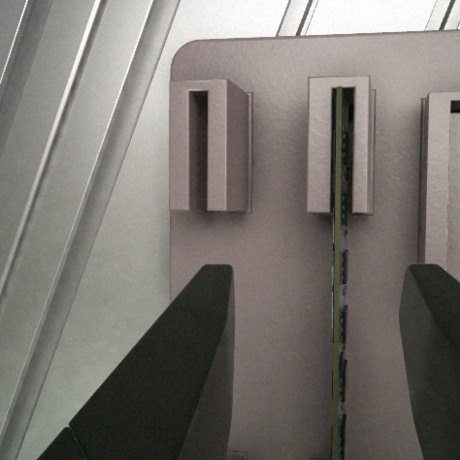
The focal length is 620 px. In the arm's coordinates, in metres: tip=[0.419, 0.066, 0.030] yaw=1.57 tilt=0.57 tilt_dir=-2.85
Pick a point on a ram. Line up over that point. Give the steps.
Ram: pixel (339, 260)
Spot straight below the gripper: (345, 253)
Offset right in the picture ≈ -0.001 m
Offset up in the picture ≈ -0.001 m
Picture right, in the arm's axes = (cos(yaw), sin(yaw)) = (cos(1.57), sin(1.57)) = (0.001, 1.000)
Picture up, in the arm's axes = (-sin(yaw), cos(yaw)) = (-1.000, 0.001)
Move = offset right · picture right + offset up · picture up = -0.001 · (0.001, 1.000) + (-0.001) · (-1.000, 0.001) = (0.001, -0.001) m
Target = tip + move = (0.419, 0.066) + (0.001, -0.001) = (0.420, 0.065) m
Length of the move = √(0.001² + (-0.001)²) = 0.001 m
Already lined up (within 0.02 m)? 0.001 < 0.02, so yes
